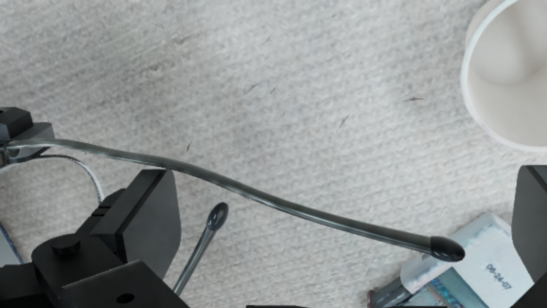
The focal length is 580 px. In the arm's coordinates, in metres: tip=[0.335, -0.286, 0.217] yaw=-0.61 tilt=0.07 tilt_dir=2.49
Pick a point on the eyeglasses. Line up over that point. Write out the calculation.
Eyeglasses: pixel (73, 190)
Going straight down, the gripper lands at: (365, 46)
Error right in the picture ~ -0.099 m
Error up in the picture ~ -0.019 m
Picture right, in the arm's axes = (cos(yaw), sin(yaw)) = (cos(-0.61), sin(-0.61)) = (0.820, -0.573)
Picture up, in the arm's axes = (-sin(yaw), cos(yaw)) = (0.573, 0.820)
Move = error right * picture right + error up * picture up = -0.099 * (0.820, -0.573) + (-0.019) * (0.573, 0.820) = (-0.092, 0.041) m
Target = tip + move = (0.335, -0.286) + (-0.092, 0.041) = (0.243, -0.245) m
Distance to move = sqrt((-0.092)**2 + 0.041**2) = 0.101 m
Lined up already (within 0.02 m)? 0.101 >= 0.02, so no
